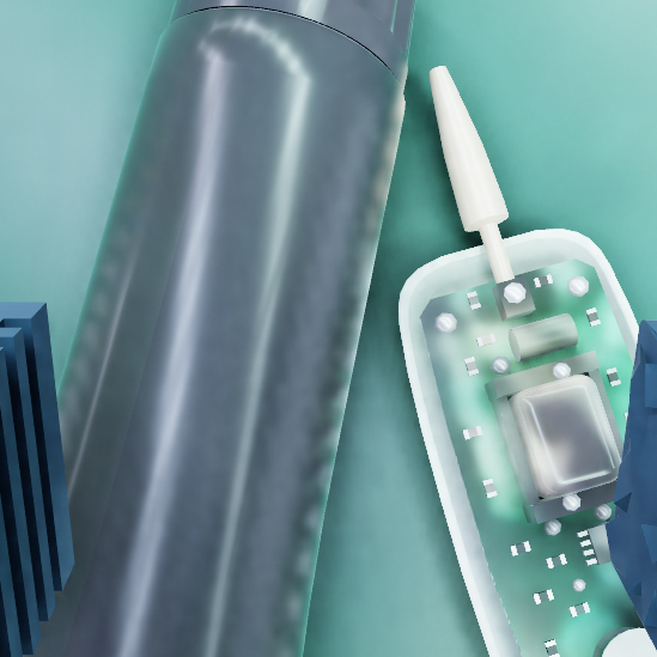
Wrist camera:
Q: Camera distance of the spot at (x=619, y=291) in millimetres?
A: 133mm
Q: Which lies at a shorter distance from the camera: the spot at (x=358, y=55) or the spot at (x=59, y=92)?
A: The spot at (x=358, y=55)
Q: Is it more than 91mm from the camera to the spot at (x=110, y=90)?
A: Yes
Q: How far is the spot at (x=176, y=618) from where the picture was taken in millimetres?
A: 95mm
